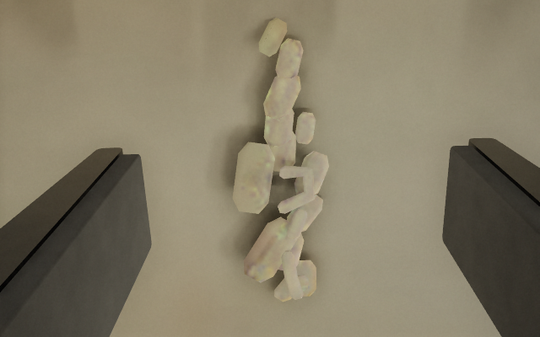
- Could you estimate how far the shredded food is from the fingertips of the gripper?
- 37 millimetres
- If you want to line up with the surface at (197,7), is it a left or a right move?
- Left
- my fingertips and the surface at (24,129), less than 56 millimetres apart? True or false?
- False
